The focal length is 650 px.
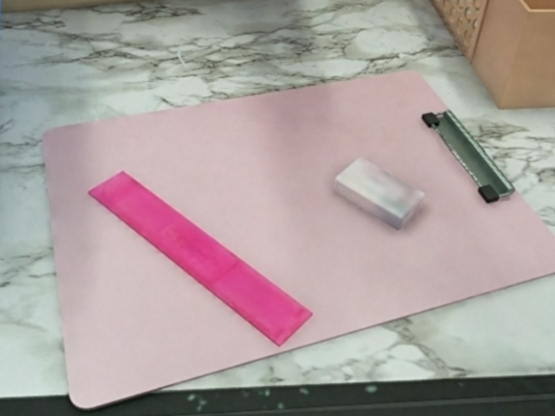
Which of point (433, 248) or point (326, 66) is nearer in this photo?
point (433, 248)

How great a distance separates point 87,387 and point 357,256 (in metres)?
0.17

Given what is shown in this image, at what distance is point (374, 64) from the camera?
55.3cm

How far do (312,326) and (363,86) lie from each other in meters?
0.23

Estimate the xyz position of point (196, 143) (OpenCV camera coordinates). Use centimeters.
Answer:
(-5.8, -4.7, 46.8)

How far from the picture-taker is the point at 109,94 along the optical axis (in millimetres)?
507

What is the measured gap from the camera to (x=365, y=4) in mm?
625

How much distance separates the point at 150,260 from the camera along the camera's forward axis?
0.39 m

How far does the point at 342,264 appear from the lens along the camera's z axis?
0.40 meters

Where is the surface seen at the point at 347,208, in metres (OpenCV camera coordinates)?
(0.047, 0.000, 0.430)

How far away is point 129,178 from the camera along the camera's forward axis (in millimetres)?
437

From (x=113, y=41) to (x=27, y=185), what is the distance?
0.587ft

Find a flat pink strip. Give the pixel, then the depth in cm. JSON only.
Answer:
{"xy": [268, 303], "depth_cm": 37.3}

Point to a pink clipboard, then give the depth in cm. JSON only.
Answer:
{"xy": [483, 226], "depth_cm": 42.3}

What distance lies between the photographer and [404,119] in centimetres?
49.7

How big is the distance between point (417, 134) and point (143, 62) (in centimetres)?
23.5

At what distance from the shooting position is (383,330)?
37.0 centimetres

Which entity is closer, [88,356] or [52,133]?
[88,356]
